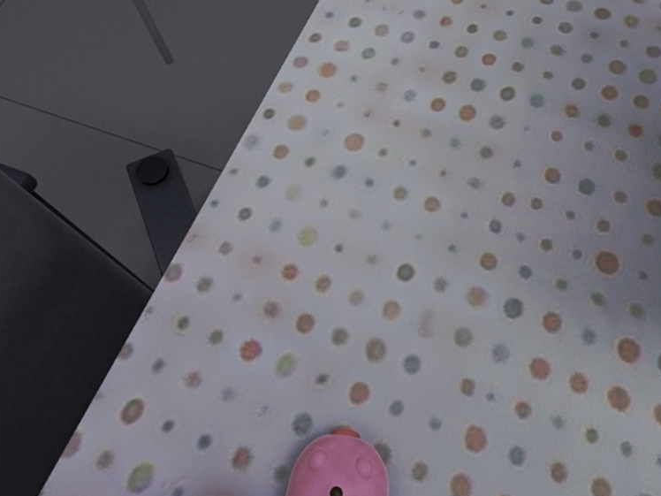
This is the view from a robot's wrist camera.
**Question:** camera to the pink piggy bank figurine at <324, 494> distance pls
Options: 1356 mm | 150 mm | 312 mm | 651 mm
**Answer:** 150 mm

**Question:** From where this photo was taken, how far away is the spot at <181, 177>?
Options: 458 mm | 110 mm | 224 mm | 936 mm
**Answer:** 936 mm

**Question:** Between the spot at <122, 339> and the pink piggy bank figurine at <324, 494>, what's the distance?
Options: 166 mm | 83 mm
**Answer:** 166 mm

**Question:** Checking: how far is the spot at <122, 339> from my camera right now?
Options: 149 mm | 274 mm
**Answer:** 274 mm

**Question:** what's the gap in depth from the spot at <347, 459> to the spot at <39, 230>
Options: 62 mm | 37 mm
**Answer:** 37 mm

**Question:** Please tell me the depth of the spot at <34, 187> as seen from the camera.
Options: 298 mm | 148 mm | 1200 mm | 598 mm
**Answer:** 598 mm

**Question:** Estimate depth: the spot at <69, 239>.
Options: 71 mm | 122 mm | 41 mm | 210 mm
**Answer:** 210 mm

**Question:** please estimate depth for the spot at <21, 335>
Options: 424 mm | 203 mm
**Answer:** 203 mm

